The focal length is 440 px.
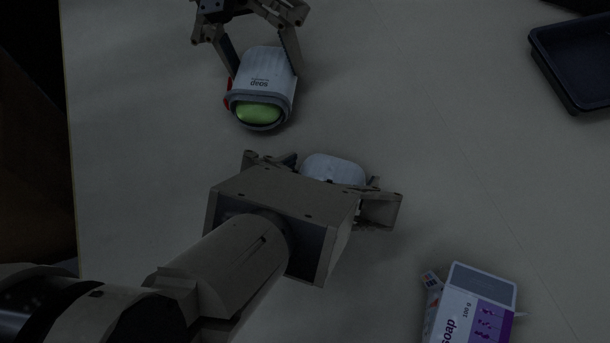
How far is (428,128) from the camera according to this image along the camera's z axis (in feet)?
1.56

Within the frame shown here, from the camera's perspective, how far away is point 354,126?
1.584 ft

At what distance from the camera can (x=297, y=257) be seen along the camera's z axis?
0.853ft

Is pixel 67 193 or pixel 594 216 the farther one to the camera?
pixel 67 193

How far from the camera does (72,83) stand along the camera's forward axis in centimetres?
54.0

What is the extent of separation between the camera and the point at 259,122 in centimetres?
46.9

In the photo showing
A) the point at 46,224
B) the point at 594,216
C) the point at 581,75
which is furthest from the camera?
the point at 46,224

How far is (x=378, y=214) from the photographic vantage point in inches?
14.15

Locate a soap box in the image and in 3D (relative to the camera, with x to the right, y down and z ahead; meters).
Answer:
(488, 301), at (0.145, 0.103, 0.350)

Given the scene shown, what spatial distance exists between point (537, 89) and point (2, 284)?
0.51m

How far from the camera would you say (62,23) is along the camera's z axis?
592 millimetres

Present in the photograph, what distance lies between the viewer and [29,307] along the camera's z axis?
134 millimetres

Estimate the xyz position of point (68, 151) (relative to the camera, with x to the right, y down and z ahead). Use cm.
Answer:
(-58.0, -4.8, 108.6)

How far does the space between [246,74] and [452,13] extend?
277 mm

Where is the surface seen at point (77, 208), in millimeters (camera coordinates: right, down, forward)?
(-234, 38, 457)

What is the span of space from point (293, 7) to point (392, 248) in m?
0.26

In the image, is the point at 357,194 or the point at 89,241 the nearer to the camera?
the point at 357,194

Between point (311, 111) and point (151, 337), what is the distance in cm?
37.8

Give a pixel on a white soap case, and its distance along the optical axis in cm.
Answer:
(263, 70), 47.3 cm
